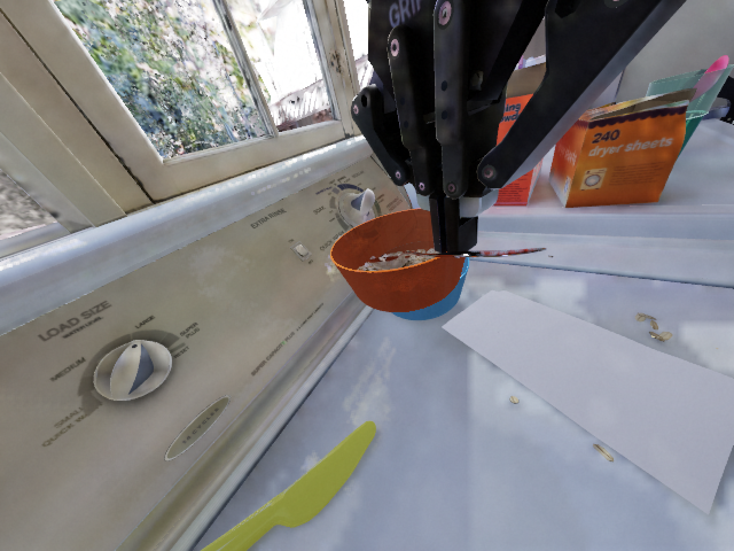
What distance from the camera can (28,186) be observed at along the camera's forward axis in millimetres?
267

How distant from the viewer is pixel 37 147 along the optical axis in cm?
25.3

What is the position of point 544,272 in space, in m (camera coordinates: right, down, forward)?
(0.222, -0.004, 0.274)

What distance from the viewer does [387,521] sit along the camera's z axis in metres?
0.13

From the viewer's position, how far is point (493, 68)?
76mm

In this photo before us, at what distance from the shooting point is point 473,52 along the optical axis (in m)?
0.08

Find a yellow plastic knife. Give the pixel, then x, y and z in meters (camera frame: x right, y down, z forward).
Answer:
[310,484], at (-0.040, 0.147, 0.153)

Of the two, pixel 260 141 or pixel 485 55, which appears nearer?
pixel 485 55

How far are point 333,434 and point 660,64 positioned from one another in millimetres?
1428

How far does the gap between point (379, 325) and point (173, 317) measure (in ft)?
0.64

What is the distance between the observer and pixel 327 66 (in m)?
0.60

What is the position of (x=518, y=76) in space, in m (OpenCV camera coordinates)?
(0.236, -0.309, 0.338)

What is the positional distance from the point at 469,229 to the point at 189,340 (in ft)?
0.74

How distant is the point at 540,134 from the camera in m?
0.07

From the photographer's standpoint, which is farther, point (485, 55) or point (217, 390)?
point (217, 390)

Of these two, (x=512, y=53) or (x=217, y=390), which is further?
(x=217, y=390)

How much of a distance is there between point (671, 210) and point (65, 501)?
0.66 metres

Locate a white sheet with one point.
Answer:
[695,403]

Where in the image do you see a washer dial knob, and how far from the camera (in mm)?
[364,201], 301 mm

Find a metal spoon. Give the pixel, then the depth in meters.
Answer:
[397,263], 0.187 meters

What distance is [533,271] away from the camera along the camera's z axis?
280 millimetres

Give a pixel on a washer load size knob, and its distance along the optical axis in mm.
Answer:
(129,371), 138 mm
